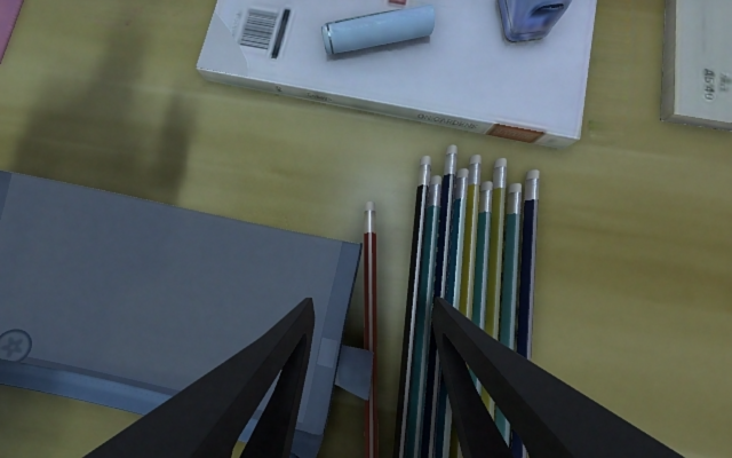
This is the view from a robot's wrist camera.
Question: What distance separates the surface at 74,457 from the camera (centimeters)?
Answer: about 12.5 cm

Question: What depth does the camera see the red pencil near 373,317 at (centimeters)?
Answer: about 12.8 cm

Question: Tell me the distance from the camera to the black striped pencil near 422,210. Give it in centimeters.
Answer: about 13.5 cm

Question: Report the depth value at the green pencil near 477,286. Give it in centimeters.
Answer: about 13.1 cm

Question: Tell me how far into the scene the dark blue striped pencil near 531,176 sits, measured from the camera. Give it in centimeters.
Answer: about 13.9 cm

Question: Let me check the distance from the red pencil near 373,317 to the black striped pencil near 422,210. Give it in centimeters.
Answer: about 6.7 cm

Question: Less than 8 cm from the camera: is that where the surface at 98,117 is?
Answer: no

Question: I'd like the distance from the camera to the surface at 477,101. Give it in centimeters.
Answer: about 13.7 cm

